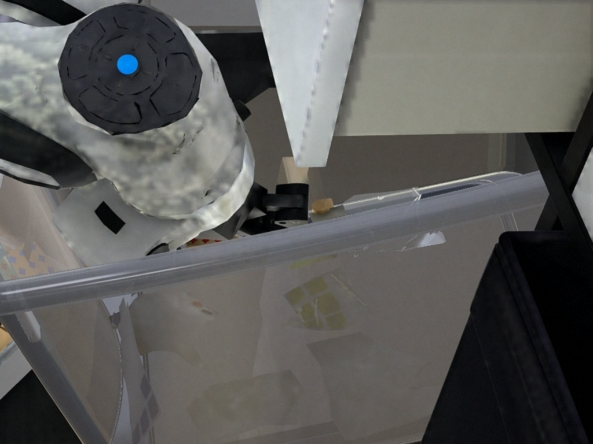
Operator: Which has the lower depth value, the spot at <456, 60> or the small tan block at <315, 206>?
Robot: the spot at <456, 60>
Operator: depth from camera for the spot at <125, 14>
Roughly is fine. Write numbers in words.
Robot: sixty-seven centimetres
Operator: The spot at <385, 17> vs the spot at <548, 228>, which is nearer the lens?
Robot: the spot at <385, 17>
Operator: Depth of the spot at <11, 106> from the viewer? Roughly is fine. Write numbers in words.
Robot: seventy centimetres
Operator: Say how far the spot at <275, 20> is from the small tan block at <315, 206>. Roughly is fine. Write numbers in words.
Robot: forty-two centimetres
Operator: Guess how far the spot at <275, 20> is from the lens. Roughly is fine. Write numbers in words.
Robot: sixty-nine centimetres
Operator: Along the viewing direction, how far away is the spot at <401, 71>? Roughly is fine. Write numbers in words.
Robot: sixty-three centimetres
